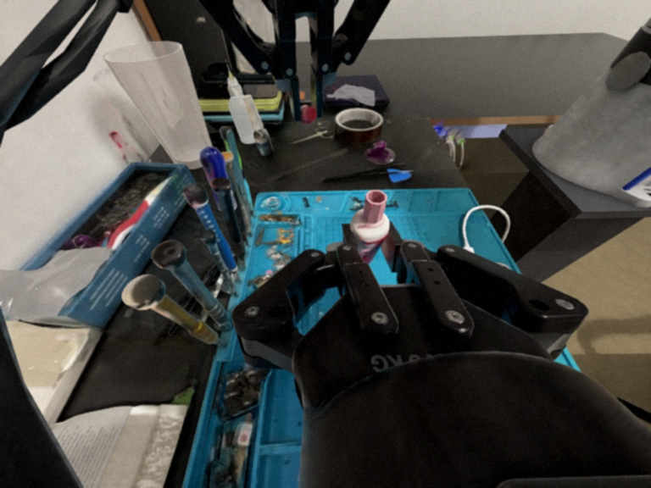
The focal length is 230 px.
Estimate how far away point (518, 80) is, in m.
0.560
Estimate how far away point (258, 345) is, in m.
0.085
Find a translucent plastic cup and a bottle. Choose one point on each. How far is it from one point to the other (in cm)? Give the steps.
Translucent plastic cup: at (146, 77), depth ≈ 25.5 cm
Bottle: at (369, 242), depth ≈ 15.0 cm
Difference in the image plane ≈ 29.7 cm
Depth difference = 25.5 − 15.0 = 10.5 cm
Distance = √(difference in the image plane² + depth difference²) = √(29.7² + 10.5²) = 31.5 cm
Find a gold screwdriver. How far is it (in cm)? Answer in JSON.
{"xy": [152, 298], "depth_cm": 10.0}
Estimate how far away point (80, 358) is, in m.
0.193
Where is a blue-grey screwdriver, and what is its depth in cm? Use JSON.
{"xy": [175, 254], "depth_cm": 11.6}
